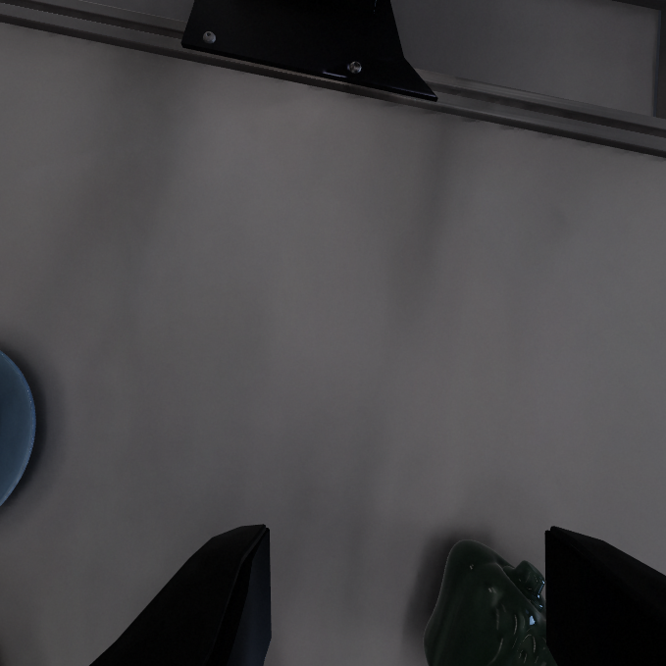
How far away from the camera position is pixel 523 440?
0.499 feet

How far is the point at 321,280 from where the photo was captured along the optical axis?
0.160 metres

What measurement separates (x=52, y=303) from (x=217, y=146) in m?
0.122

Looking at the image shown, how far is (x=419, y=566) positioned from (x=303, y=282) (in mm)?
151

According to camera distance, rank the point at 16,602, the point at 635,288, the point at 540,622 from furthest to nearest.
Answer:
the point at 635,288 → the point at 16,602 → the point at 540,622

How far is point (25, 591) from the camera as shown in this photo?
0.136 metres

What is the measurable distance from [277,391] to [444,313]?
0.321 feet

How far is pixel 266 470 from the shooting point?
0.480 ft

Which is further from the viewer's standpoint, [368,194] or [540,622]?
[368,194]

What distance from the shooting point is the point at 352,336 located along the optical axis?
0.156 meters

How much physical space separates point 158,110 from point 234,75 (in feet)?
0.162

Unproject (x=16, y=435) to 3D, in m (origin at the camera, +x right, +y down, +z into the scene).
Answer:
(-0.151, 0.049, 0.141)

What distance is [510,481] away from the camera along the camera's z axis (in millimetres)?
149

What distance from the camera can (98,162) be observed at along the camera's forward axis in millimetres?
164

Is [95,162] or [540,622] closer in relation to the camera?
[540,622]

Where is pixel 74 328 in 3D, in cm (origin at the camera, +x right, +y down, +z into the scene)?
(-13.4, -0.2, 15.2)

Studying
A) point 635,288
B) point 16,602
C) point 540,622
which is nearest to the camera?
point 540,622

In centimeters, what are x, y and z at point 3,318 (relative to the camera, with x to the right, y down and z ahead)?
(-17.0, -0.7, 15.2)

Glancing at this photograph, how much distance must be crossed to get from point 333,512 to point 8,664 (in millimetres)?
157

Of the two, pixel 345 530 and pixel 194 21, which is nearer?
pixel 345 530

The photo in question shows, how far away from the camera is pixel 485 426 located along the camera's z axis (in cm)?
15.2

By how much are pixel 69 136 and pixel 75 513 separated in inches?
7.87

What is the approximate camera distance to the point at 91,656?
0.134 metres
